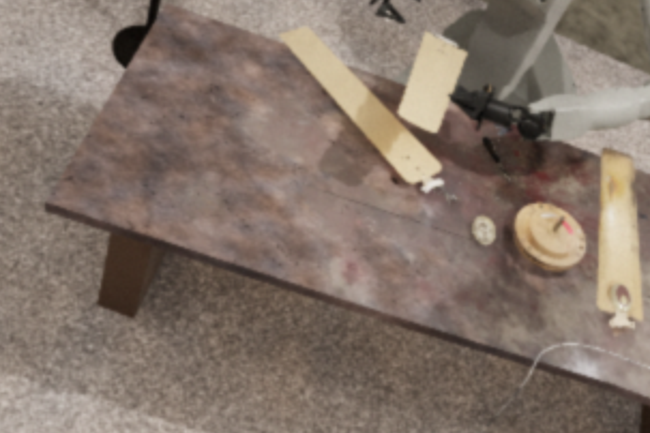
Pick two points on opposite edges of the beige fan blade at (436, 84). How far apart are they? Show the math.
Actual span ≈ 11.2 cm
Edge pixels: (411, 75), (452, 90)
Span in the image = √((452 − 411)² + (90 − 75)²) = 44 px
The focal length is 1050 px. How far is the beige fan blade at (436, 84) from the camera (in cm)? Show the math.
Depth = focal length × actual span / span in the image = 1050 × 11.2 / 44 = 267.3 cm
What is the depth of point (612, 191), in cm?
292.5
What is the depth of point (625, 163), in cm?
300.9
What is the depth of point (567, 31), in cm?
439.0
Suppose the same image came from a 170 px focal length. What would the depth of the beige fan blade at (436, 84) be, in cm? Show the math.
Depth = focal length × actual span / span in the image = 170 × 11.2 / 44 = 43.3 cm
